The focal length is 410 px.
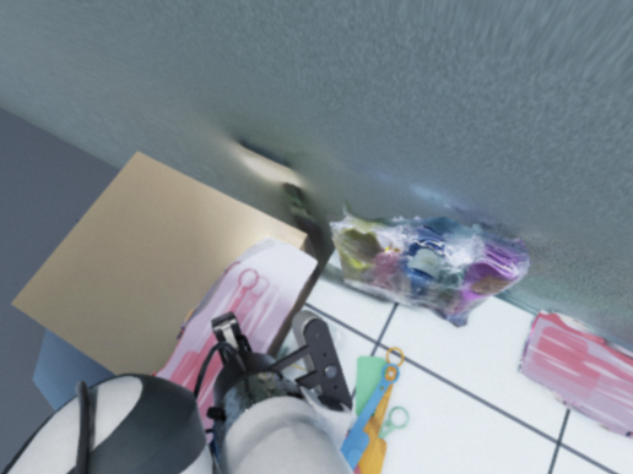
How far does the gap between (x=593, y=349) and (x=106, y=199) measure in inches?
34.08

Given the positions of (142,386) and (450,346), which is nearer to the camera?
(142,386)

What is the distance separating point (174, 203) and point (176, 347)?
235 millimetres

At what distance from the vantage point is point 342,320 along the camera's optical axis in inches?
29.86

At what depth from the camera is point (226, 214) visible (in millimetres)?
693

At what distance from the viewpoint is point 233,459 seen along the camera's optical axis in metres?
0.324

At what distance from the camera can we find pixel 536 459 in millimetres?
645

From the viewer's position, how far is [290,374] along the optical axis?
28.36 inches

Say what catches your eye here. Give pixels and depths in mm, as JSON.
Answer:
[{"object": "brown cardboard box", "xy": [113, 301], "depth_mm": 667}, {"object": "orange spatula", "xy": [371, 466], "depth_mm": 665}]

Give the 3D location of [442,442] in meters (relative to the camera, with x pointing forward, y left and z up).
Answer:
(0.672, -0.207, -0.334)

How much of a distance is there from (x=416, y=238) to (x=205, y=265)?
33.6 cm

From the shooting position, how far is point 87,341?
0.652 metres

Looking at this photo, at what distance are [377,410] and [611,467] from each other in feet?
1.212

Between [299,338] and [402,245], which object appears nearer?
[299,338]

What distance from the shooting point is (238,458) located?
0.316 meters

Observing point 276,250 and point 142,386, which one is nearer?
point 142,386

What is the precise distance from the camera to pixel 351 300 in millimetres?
768

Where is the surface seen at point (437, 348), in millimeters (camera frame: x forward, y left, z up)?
(719, -216, -197)
